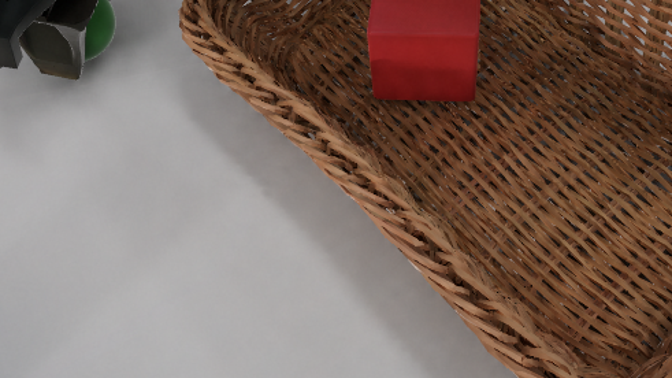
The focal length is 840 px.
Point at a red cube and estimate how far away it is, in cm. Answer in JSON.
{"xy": [423, 28], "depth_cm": 36.7}
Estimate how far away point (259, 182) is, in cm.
40.8
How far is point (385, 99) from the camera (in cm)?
40.5
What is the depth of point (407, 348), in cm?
35.3
